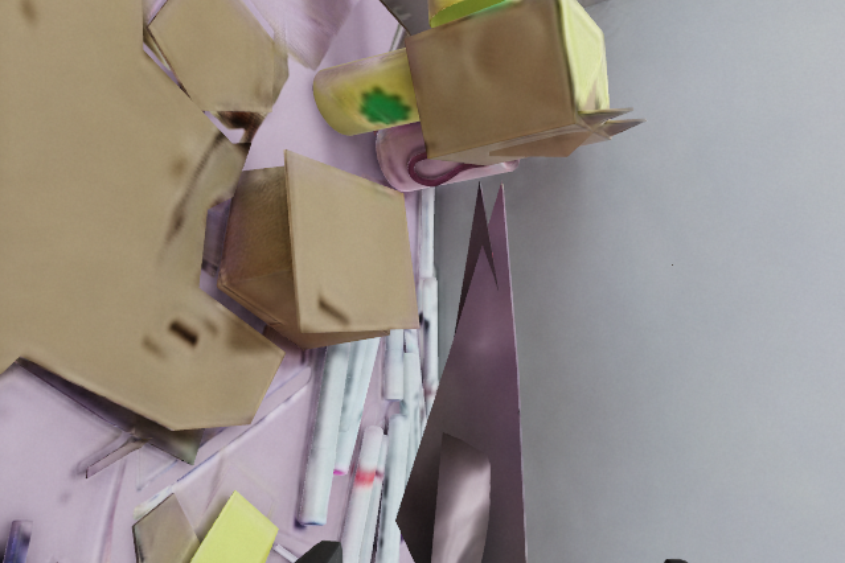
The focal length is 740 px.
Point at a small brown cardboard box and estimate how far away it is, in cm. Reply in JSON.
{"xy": [324, 238], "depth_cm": 41.2}
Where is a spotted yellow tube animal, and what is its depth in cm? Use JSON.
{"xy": [496, 66], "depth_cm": 47.0}
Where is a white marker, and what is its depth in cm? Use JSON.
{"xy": [369, 360], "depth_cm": 53.6}
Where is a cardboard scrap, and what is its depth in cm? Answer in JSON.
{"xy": [224, 53], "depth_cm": 46.4}
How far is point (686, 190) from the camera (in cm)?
59.0
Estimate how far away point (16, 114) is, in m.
0.328
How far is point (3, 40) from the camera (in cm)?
32.8
